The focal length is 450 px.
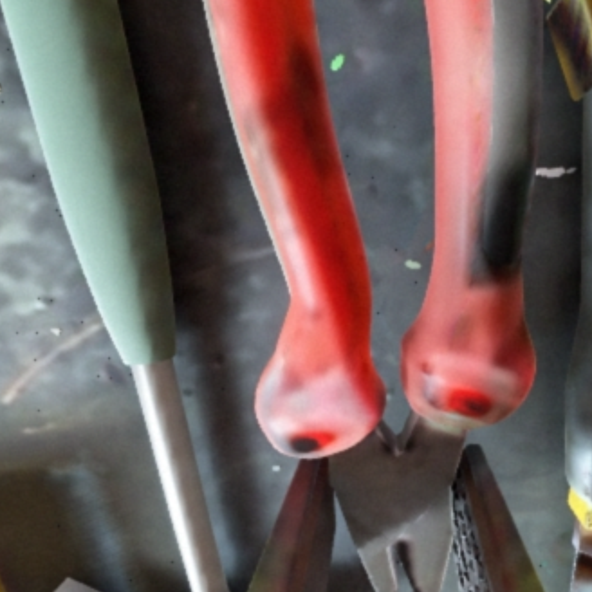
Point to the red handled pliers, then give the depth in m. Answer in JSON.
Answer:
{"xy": [484, 354], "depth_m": 0.073}

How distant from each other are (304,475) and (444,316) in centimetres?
4.6

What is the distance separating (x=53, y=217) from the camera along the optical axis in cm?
15.0

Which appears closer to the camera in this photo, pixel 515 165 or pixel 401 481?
pixel 515 165

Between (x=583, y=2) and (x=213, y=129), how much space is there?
3.57 inches

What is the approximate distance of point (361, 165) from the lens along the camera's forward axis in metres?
0.130

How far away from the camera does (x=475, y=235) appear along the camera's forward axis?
73mm

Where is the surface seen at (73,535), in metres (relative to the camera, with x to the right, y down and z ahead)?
(-0.076, 0.088, 0.164)

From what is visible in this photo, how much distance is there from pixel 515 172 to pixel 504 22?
0.019 m

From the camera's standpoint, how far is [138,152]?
128 millimetres

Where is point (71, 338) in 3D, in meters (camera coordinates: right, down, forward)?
(-0.064, 0.017, 0.154)

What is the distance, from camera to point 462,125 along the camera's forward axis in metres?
0.071

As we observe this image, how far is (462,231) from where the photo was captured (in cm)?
7.4

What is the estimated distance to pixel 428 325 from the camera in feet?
0.264

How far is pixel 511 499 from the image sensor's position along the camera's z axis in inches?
5.07

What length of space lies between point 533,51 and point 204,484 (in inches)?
5.73
